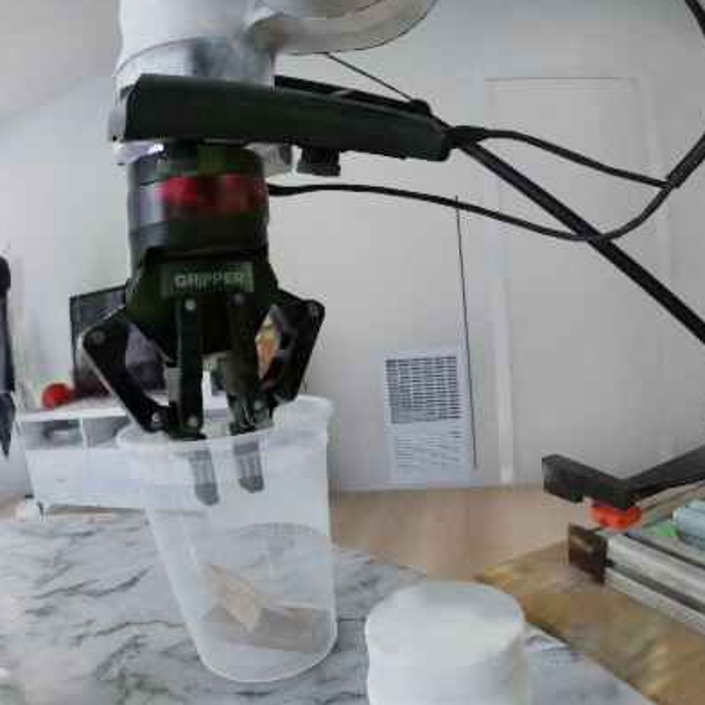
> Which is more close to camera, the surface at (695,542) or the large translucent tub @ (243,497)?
large translucent tub @ (243,497)
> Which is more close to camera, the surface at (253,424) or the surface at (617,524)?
surface at (253,424)
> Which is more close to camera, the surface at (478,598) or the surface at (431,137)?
surface at (478,598)
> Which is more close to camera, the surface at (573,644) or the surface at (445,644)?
surface at (445,644)
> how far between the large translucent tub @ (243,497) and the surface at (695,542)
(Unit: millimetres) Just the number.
351
